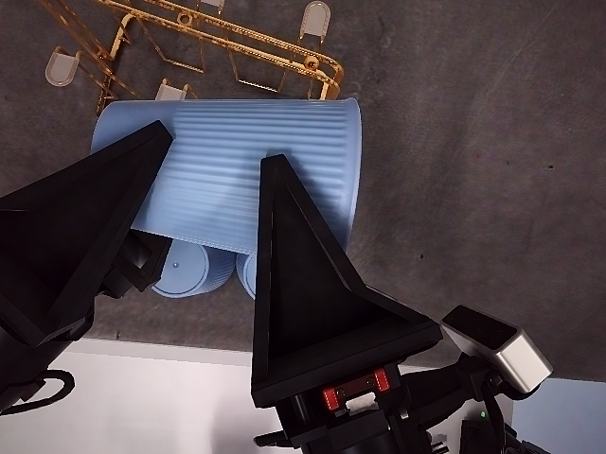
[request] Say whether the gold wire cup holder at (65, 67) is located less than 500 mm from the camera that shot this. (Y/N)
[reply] Y.
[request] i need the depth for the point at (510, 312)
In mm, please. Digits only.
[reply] 482
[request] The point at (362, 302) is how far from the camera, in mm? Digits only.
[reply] 151
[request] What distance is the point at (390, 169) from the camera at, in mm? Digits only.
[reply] 470
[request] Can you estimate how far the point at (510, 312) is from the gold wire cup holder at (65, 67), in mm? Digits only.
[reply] 502
